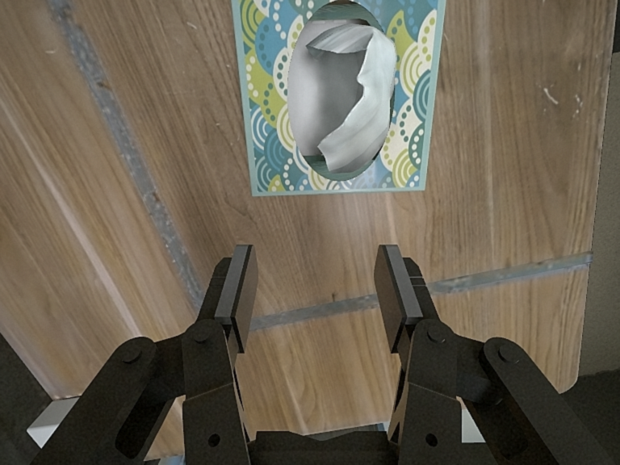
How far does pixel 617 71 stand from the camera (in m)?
1.064

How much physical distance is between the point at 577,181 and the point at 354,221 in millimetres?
236

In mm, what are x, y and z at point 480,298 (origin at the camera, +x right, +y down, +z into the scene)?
(210, 81, 375)

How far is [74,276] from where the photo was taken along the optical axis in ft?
1.200

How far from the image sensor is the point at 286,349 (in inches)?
15.98

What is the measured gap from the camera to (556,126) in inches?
11.84

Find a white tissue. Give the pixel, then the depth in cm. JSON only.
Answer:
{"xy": [372, 129], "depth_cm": 16.5}

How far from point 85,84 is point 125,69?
0.042 meters

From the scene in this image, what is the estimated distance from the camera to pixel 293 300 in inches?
14.86

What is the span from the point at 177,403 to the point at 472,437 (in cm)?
137.2

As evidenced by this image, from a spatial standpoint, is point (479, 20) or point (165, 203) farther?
point (165, 203)

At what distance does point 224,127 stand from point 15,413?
1.519 ft

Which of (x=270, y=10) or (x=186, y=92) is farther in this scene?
(x=186, y=92)

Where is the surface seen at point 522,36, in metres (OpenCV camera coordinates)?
(0.190, -0.175, 0.273)

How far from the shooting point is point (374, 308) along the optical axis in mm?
382

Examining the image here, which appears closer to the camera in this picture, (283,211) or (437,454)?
(437,454)

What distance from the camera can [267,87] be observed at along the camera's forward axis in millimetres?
172

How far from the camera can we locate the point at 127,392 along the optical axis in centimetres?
7.8
